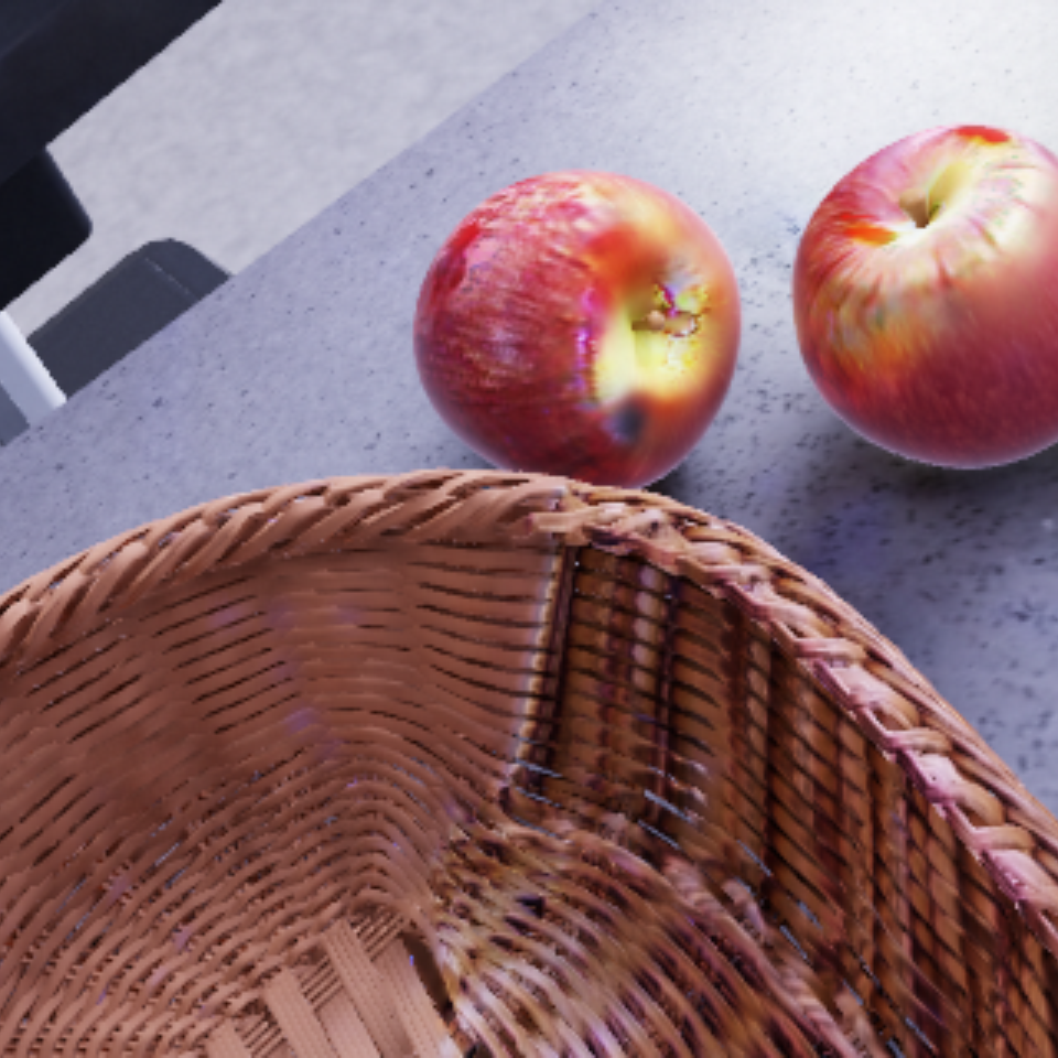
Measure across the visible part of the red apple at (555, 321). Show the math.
Actual span ≈ 7.6 cm
Edge pixels: (416, 300), (740, 350)
Span in the image = √((740 − 416)² + (350 − 300)²) = 328 px
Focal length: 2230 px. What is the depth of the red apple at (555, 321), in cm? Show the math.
Depth = focal length × actual span / span in the image = 2230 × 7.6 / 328 = 51.7 cm
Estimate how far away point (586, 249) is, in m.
0.493
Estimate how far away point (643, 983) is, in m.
0.466
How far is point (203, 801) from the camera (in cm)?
50.4
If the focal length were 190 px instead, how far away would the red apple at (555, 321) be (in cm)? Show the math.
Depth = focal length × actual span / span in the image = 190 × 7.6 / 328 = 4.4 cm
